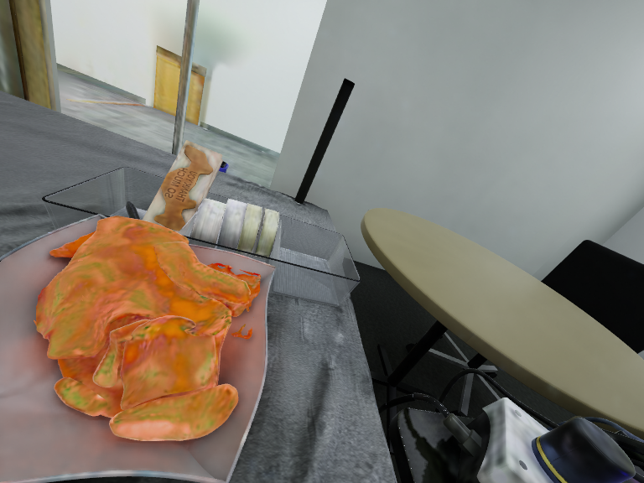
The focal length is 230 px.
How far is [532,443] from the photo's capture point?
188mm

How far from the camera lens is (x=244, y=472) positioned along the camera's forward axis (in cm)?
15.2

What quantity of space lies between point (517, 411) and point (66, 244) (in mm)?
418

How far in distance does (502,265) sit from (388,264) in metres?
0.732

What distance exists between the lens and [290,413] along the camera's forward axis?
0.195 metres

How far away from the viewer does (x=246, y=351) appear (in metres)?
0.185

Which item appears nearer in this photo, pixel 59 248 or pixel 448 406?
pixel 59 248

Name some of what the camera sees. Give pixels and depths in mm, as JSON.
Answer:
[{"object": "white roll", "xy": [211, 230], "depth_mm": 265}, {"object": "yellow spool", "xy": [251, 223], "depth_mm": 296}]

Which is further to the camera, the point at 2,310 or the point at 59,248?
the point at 59,248

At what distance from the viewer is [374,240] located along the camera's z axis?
2.111ft

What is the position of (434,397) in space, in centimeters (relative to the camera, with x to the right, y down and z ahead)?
(55.5, 76.5, 114.7)

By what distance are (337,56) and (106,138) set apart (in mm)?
1358

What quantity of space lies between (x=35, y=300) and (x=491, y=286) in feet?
2.937

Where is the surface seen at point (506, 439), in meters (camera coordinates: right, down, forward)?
(0.145, 0.156, 0.183)

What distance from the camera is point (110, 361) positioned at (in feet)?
0.498

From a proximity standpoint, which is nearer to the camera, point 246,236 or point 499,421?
point 499,421

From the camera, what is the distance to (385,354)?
123.9cm

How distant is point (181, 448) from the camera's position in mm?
134
